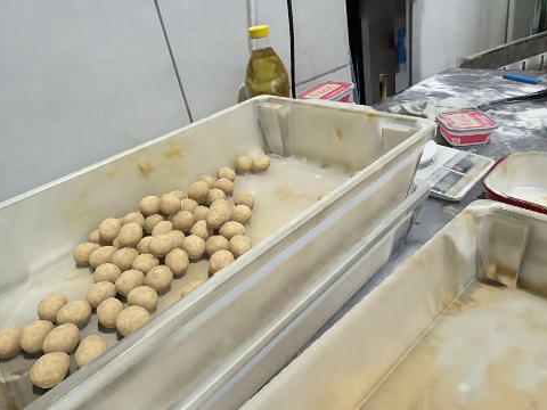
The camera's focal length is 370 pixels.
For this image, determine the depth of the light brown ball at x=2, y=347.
Estimated at 32.5 cm.
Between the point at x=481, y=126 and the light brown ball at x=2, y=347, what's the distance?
I'd say 79.9 cm.
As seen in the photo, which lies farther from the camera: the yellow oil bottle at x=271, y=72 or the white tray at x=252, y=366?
It's the yellow oil bottle.
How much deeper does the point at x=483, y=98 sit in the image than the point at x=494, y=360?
Just about 59.6 cm.
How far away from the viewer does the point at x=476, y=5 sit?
It's roughly 133.3 cm from the lens.
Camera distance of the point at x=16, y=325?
The depth is 37.2 cm.
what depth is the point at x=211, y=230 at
About 44.8 cm.
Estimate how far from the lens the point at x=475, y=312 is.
39.7 cm, roughly.
